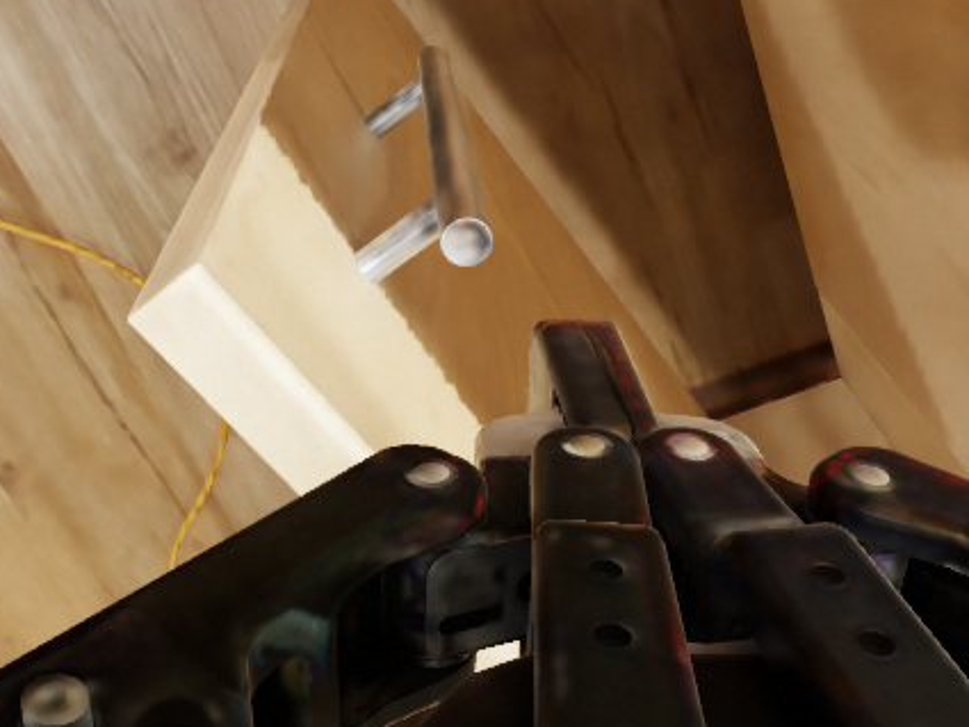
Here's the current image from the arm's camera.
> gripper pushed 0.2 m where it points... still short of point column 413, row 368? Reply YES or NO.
NO
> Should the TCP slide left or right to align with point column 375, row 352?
left
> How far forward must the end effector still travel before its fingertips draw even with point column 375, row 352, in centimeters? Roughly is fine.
7 cm
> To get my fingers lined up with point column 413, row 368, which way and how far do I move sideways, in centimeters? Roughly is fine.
left 2 cm
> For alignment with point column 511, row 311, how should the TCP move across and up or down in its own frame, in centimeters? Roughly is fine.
right 2 cm, down 9 cm
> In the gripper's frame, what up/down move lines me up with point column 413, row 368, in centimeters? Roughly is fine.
down 4 cm
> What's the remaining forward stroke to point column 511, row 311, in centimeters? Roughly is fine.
24 cm
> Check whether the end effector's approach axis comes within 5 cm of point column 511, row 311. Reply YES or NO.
NO
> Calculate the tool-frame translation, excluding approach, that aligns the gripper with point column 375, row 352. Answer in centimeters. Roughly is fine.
left 3 cm, down 3 cm
